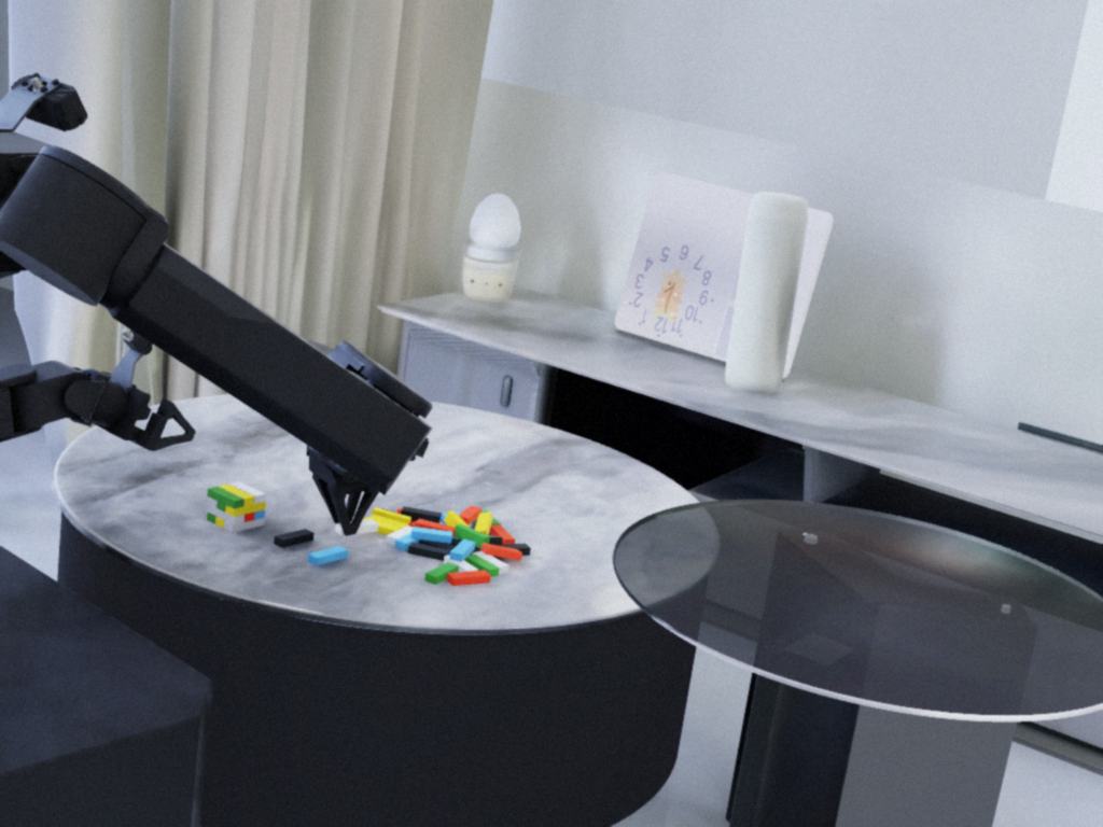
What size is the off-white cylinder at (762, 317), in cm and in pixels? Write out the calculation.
Physical span ≈ 33.7 cm
Edges: (751, 392), (781, 192)
Apparent span = √((781 - 751)² + (392 - 192)²) = 202 px
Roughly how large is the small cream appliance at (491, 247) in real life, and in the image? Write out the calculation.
Physical span ≈ 20.3 cm
Edges: (487, 301), (497, 193)
Apparent span = √((497 - 487)² + (301 - 193)²) = 108 px
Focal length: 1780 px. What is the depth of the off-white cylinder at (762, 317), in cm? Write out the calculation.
Depth = focal length · physical span / apparent span = 1780 · 33.7 / 202 = 297.0 cm
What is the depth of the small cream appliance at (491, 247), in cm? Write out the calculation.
Depth = focal length · physical span / apparent span = 1780 · 20.3 / 108 = 334.6 cm
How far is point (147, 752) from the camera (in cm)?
180.7
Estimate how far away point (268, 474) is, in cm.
241.8
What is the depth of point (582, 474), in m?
2.60
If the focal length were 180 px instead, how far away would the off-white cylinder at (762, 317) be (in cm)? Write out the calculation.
Depth = focal length · physical span / apparent span = 180 · 33.7 / 202 = 30.0 cm
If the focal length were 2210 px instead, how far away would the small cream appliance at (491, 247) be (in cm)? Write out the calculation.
Depth = focal length · physical span / apparent span = 2210 · 20.3 / 108 = 415.4 cm
